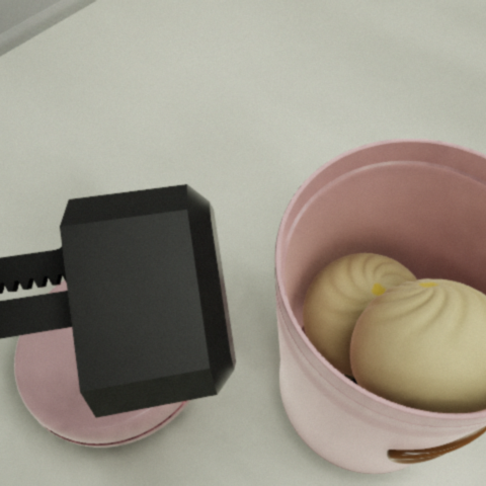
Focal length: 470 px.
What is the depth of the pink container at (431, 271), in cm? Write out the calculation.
Actual size ≈ 12.3 cm
Endpoints: (426, 138), (440, 455)
Size in the image = √((440 − 426)² + (455 − 138)²) = 317 px
Distance = focal length × actual size ÷ size in the image = 470 × 12.3 ÷ 317 = 18.2 cm
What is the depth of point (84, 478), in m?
0.257
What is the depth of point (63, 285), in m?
0.287
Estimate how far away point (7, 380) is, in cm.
28.1
